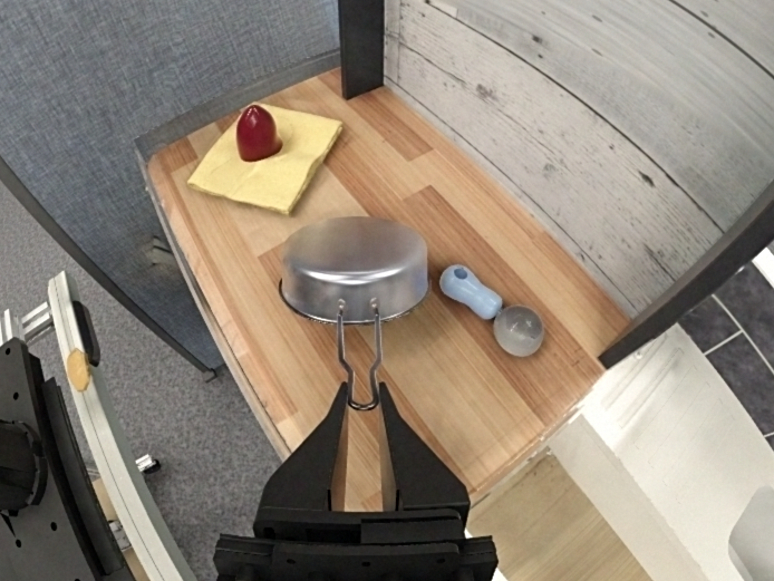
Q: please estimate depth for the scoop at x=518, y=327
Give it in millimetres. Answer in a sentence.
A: The scoop at x=518, y=327 sits about 258 millimetres away.
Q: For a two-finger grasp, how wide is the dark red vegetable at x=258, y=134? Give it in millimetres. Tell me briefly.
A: About 36 millimetres.
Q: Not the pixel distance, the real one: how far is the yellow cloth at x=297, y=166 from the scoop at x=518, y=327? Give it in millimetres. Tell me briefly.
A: Approximately 214 millimetres.
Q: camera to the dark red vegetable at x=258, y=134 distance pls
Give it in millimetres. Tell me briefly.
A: About 331 millimetres from the camera.
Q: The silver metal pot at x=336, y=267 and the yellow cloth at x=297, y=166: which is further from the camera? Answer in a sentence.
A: The yellow cloth, it's more distant.
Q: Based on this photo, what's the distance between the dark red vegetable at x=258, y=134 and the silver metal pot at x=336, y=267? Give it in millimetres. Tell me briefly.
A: About 163 millimetres apart.
